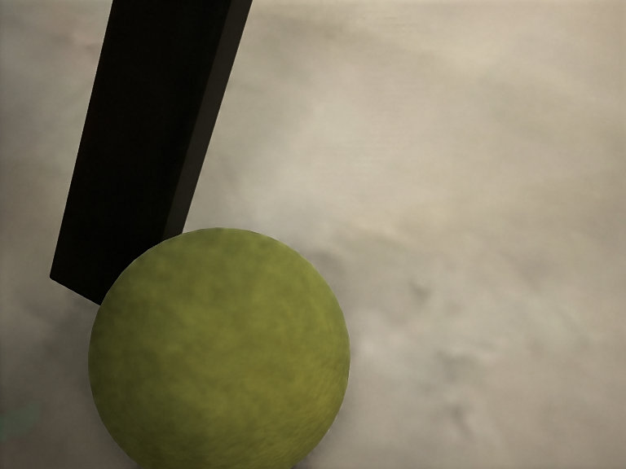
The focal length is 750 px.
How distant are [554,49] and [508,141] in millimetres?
58

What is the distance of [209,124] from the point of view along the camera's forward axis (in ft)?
0.64

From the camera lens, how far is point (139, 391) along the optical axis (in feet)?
0.52

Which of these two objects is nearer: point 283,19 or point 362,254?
point 362,254

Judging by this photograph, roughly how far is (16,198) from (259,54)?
0.354 ft

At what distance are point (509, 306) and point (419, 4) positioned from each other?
145 mm

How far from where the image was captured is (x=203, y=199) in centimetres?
25.5

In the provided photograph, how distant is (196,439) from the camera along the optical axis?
0.523 feet

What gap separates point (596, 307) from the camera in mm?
243

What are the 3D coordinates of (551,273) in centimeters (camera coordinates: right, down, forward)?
(7.9, 1.3, 24.9)

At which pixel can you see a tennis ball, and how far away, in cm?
(188, 340), 15.8 cm

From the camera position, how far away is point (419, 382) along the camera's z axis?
22.4 cm

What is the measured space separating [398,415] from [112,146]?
111 mm

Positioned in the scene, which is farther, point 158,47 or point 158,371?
point 158,47

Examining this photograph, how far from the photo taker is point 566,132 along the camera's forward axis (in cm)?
28.4

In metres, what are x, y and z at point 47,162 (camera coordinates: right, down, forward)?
(-0.092, -0.025, 0.259)

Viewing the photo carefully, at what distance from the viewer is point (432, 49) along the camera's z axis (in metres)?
0.30

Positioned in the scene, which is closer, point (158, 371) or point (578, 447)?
point (158, 371)
